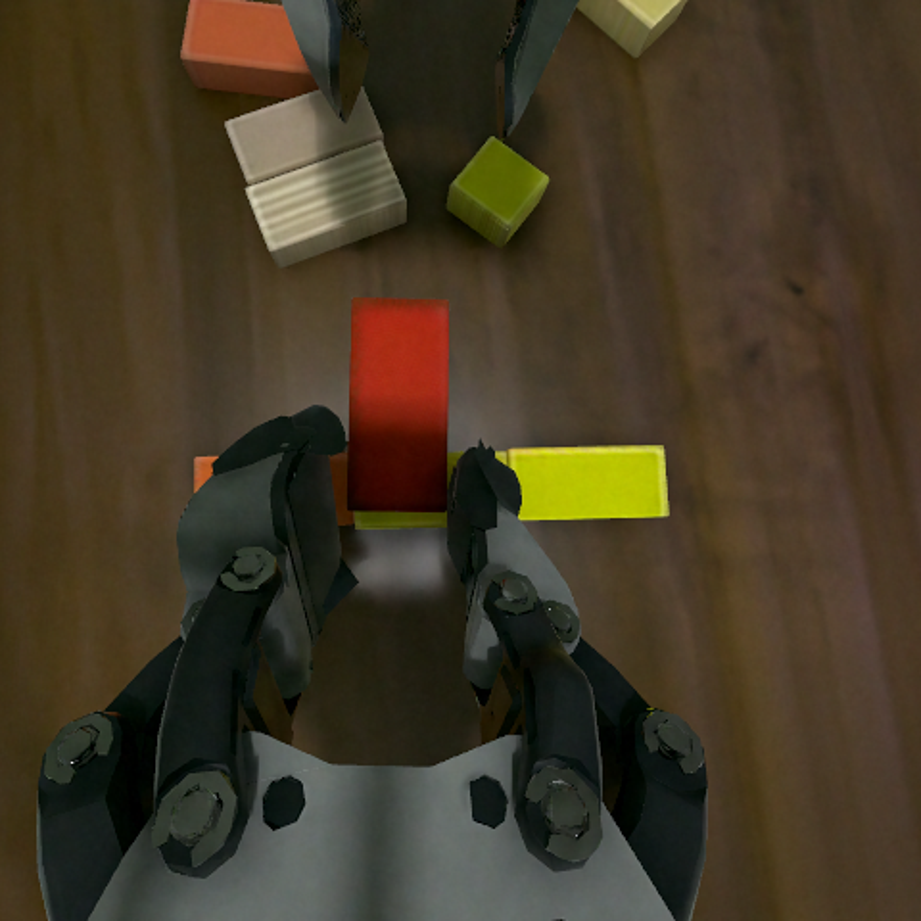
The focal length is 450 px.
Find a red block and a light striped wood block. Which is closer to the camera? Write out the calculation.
Red block: pixel (411, 394), depth ~ 12.8 cm
Light striped wood block: pixel (283, 206), depth ~ 18.0 cm
Compare the depths: 12.8 < 18.0
Answer: red block
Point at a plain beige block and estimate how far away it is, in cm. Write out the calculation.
Location: (252, 135)
Edges: (236, 153), (372, 109)
Apparent size = sqrt((372 - 236)**2 + (153 - 109)**2) = 143 px
Real size ~ 5.9 cm
Distance = focal length * real size / apparent size = 450 * 5.9 / 143 = 18.6 cm
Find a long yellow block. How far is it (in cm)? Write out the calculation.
Location: (599, 494)
Edges: (586, 447), (587, 517)
Apparent size = sqrt((587 - 586)**2 + (517 - 447)**2) = 70 px
Real size ~ 2.7 cm
Distance = focal length * real size / apparent size = 450 * 2.7 / 70 = 17.4 cm
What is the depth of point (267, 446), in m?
0.089
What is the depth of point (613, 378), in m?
0.192
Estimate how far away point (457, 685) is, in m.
0.179
